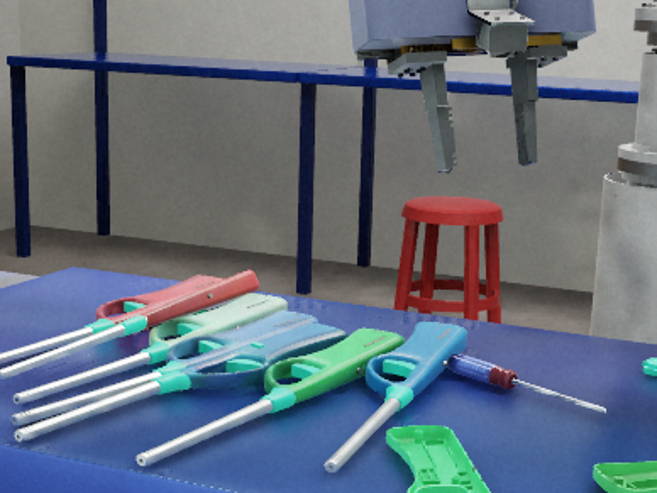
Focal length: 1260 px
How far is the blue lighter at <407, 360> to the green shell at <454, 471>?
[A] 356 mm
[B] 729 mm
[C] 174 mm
[C] 174 mm
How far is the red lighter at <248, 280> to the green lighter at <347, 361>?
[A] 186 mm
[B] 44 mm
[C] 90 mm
[A] 186 mm
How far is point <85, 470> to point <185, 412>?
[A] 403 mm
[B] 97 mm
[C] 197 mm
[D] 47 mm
[B] 97 mm
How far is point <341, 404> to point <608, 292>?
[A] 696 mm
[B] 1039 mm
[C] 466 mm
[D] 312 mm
[A] 696 mm
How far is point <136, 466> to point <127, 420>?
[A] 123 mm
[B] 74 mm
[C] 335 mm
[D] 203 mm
[B] 74 mm
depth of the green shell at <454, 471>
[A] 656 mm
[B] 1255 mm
[A] 656 mm
